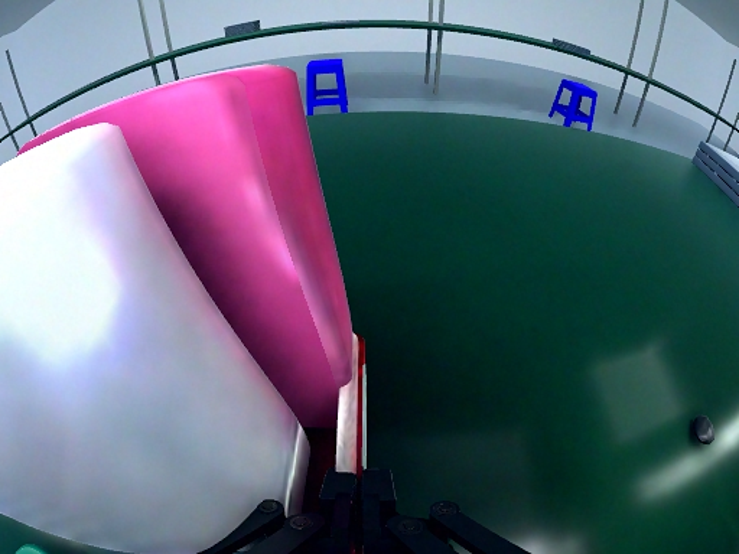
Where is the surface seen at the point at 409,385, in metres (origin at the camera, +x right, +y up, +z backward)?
(0.021, -0.057, -0.162)

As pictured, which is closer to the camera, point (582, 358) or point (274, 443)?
point (274, 443)

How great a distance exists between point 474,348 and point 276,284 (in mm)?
133

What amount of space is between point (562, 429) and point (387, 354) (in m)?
0.108

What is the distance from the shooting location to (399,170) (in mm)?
309

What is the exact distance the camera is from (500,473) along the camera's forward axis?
0.127 meters

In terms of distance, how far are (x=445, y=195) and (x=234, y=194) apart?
9.38 inches

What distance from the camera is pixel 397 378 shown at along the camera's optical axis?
165 millimetres

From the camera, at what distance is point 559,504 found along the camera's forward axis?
0.112 metres

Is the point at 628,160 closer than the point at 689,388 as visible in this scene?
No

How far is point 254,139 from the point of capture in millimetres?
65

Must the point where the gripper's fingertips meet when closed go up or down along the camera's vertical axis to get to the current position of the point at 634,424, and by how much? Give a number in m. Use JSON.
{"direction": "down", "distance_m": 0.023}

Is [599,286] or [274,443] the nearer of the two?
[274,443]

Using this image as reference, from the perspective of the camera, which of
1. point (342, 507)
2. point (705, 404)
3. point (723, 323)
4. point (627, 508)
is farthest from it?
point (723, 323)

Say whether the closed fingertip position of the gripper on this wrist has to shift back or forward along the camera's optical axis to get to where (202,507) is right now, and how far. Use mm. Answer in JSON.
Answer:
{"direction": "back", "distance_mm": 46}

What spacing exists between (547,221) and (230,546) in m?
0.302

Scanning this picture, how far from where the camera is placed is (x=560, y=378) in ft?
0.522

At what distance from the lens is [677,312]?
0.603ft

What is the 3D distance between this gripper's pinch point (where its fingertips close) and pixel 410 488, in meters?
0.052

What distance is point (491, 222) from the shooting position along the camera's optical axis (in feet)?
0.832

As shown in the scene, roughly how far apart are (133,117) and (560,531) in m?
0.228

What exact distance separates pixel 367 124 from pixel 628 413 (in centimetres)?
41.6

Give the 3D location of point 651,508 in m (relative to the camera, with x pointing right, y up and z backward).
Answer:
(0.157, -0.129, -0.096)

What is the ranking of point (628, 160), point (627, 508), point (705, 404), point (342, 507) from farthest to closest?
1. point (628, 160)
2. point (705, 404)
3. point (627, 508)
4. point (342, 507)

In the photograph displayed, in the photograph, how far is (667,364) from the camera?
0.508 feet

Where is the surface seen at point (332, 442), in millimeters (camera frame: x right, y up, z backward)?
(-16, -71, -125)

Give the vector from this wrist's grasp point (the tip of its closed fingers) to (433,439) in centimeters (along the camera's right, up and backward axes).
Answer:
(3.4, -1.4, -5.0)
